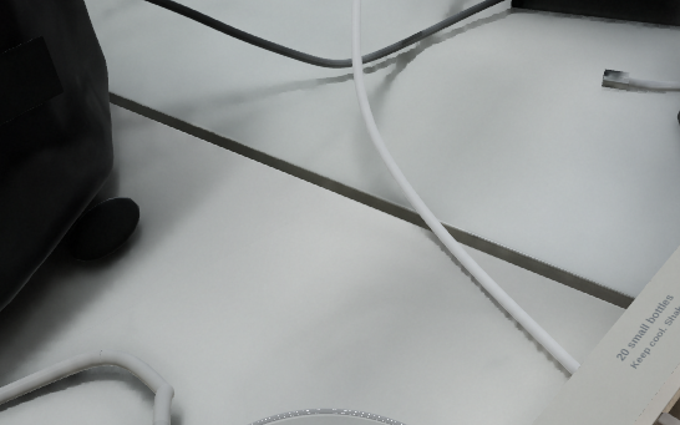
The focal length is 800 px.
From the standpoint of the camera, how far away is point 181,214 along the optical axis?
43.8 centimetres

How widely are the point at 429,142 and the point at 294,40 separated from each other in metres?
0.14

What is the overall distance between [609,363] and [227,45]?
34.8 cm

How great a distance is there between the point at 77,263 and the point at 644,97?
348mm

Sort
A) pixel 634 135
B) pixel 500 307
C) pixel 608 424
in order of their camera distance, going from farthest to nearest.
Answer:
pixel 634 135 > pixel 500 307 > pixel 608 424

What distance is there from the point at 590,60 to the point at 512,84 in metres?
0.06

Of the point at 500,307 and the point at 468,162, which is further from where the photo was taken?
the point at 468,162

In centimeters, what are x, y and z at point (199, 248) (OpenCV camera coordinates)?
(-7.4, 1.9, 42.0)

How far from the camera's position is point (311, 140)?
1.595ft

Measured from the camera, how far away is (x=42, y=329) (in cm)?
37.8

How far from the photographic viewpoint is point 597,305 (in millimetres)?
394

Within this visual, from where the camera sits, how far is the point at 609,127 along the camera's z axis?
49.4 cm

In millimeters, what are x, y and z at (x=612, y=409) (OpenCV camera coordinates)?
(101, 74, 309)

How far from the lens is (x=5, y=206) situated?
0.36m

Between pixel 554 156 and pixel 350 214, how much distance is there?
4.89 inches

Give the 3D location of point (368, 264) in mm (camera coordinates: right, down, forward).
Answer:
(14, 27, 412)

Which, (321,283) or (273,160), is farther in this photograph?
(273,160)

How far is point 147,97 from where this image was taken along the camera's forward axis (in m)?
0.52

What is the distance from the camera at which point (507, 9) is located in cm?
59.1

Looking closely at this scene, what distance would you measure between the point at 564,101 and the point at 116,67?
290 mm

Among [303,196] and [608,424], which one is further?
[303,196]

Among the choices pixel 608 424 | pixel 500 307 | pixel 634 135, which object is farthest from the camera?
pixel 634 135

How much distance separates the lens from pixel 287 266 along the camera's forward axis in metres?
0.41
